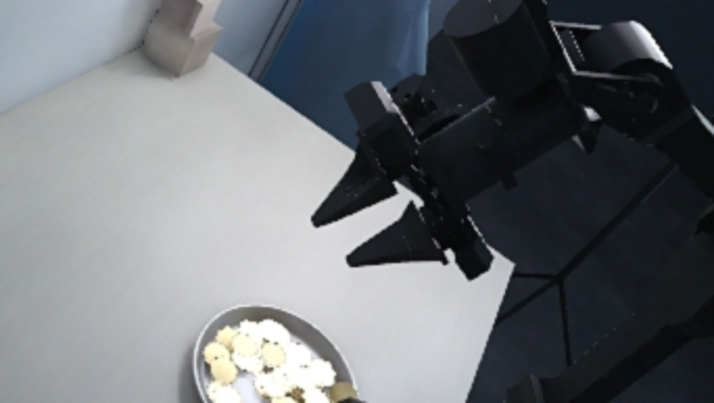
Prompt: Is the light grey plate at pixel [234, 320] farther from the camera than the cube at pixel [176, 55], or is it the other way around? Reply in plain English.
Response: The cube is further.

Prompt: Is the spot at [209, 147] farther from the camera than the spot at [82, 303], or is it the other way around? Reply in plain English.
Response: The spot at [209, 147] is further.

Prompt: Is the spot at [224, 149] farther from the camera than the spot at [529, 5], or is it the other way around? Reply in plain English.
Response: The spot at [224, 149] is further.

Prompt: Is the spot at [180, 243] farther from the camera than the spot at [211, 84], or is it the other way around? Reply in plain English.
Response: The spot at [211, 84] is further.

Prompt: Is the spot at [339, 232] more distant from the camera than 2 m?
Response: no

